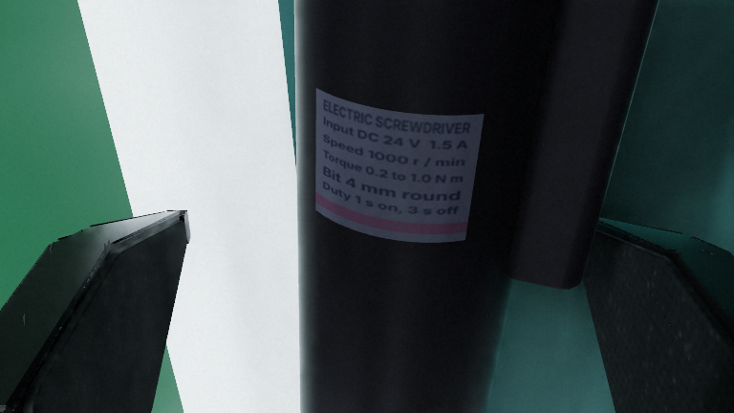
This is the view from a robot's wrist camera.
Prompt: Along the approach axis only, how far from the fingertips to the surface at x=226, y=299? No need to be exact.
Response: 0.02 m

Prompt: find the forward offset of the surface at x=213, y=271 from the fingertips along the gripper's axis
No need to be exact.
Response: 0.02 m

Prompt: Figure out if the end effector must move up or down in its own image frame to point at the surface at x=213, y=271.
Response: down

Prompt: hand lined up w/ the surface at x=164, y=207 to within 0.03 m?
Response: no

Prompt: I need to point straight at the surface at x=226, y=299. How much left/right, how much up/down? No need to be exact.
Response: 0.03 m to the left; 0.03 m down

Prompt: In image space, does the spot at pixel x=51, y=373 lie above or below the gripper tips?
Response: below

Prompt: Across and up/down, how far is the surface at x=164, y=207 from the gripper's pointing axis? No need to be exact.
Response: 0.04 m to the left; 0.01 m down

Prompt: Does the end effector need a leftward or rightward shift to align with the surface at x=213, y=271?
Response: left

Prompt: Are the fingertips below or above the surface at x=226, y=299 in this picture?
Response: above

